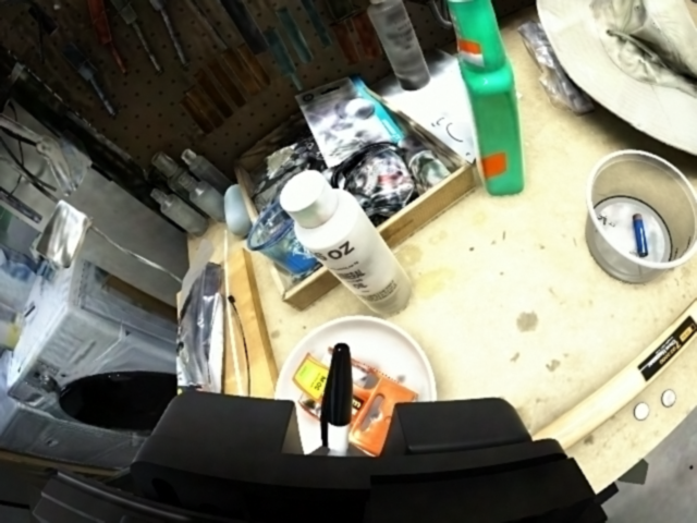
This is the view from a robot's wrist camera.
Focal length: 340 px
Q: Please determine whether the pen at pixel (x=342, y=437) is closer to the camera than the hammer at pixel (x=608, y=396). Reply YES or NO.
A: YES
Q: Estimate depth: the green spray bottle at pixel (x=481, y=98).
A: 24.1 centimetres
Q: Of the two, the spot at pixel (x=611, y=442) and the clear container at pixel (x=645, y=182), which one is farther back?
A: The clear container at pixel (x=645, y=182)
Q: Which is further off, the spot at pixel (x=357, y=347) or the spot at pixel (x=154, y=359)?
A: The spot at pixel (x=154, y=359)
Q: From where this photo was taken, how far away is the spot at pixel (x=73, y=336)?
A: 62.4 centimetres
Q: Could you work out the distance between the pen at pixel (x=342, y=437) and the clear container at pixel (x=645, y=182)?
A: 34.7 centimetres
